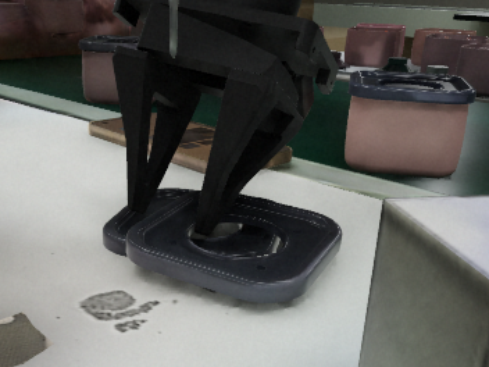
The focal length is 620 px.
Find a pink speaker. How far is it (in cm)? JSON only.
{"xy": [424, 117], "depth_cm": 44.2}
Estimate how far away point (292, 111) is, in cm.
30.1
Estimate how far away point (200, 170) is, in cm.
43.4
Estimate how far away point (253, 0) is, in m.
0.282
